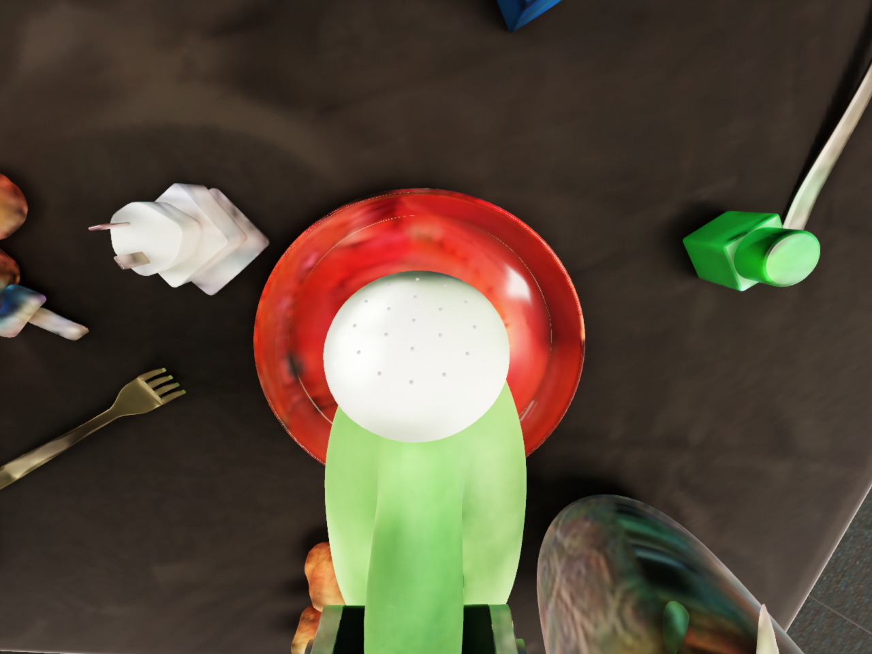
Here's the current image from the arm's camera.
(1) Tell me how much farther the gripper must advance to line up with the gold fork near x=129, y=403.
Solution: approx. 15.3 cm
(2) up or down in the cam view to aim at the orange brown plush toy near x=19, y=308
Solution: up
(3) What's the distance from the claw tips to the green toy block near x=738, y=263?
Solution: approx. 22.0 cm
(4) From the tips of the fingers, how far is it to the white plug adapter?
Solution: approx. 19.3 cm
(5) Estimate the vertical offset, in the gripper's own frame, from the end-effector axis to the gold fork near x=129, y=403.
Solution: down: 3.1 cm
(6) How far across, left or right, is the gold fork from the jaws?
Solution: left: 20.1 cm
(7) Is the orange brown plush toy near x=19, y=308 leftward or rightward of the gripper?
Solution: left
